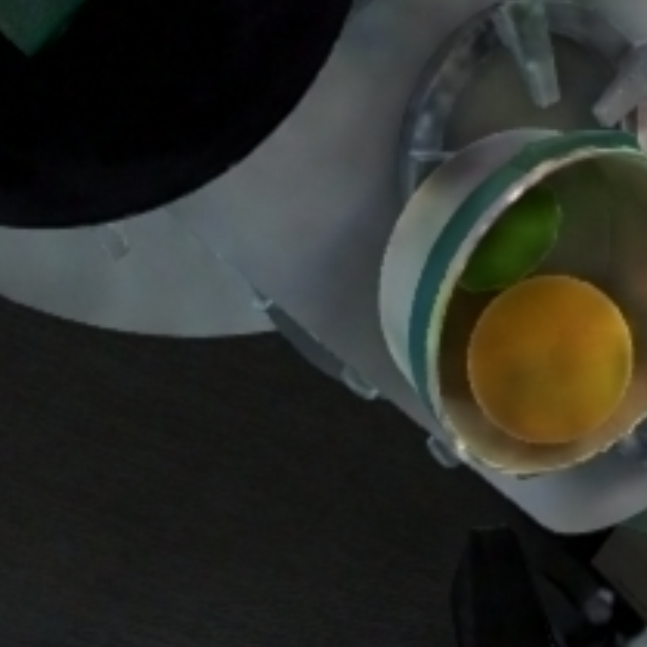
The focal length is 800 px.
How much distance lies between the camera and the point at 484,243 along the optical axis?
277 mm

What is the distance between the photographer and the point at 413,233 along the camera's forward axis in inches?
10.86

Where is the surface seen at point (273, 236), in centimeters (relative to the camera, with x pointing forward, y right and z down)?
(31.4, -2.0, -3.4)

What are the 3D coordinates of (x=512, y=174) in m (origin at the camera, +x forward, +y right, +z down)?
(0.248, 0.061, -0.046)

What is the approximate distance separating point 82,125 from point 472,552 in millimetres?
185

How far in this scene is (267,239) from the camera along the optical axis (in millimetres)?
314

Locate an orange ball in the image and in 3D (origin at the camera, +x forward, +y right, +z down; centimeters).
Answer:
(574, 338), at (27.5, 8.9, 0.7)

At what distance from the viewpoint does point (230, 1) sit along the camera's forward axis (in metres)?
0.237

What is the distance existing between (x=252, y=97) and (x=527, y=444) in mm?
175

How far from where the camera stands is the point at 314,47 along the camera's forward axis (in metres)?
0.206

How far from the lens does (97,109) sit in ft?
0.792

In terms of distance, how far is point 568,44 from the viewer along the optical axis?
0.324 metres

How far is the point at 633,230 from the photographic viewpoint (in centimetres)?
32.0

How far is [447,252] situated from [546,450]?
0.338 ft
